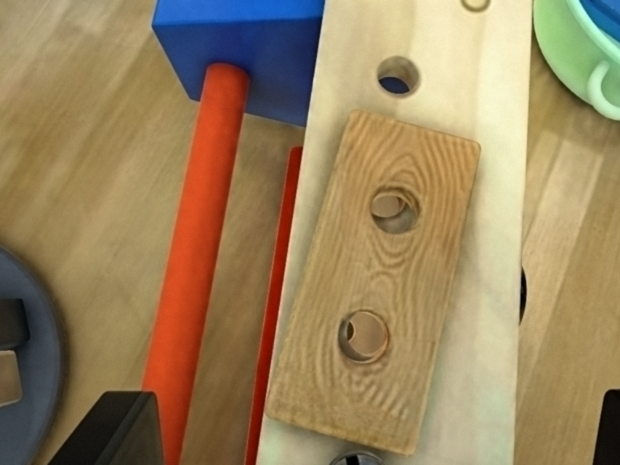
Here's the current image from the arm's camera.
1. Could you tell me how far apart point (570, 79) and point (451, 453) really are (inches)?
The real-world distance between point (570, 79) and point (451, 453) is approximately 9.3 inches.
2. Quick one: depth of point (11, 444) (inches)?
The z-distance from the camera to point (11, 444) is 8.9 inches.
3. How far is point (579, 29) to point (179, 276) (inches)?
Straight-line distance, point (579, 29) to point (179, 276): 9.2 inches.
